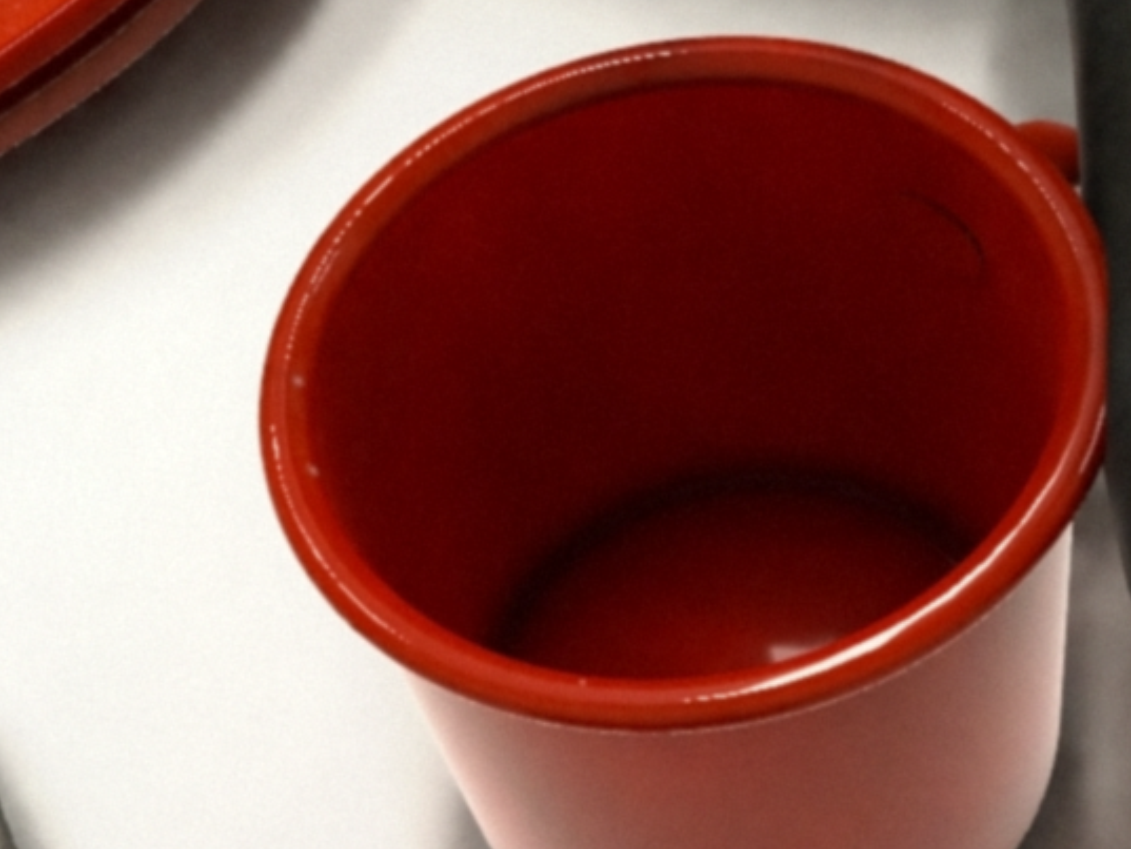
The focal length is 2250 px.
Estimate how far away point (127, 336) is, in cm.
36.5
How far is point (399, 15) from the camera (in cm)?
39.5
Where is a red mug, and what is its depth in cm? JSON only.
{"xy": [517, 373], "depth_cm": 29.1}
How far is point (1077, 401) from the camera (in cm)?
22.1
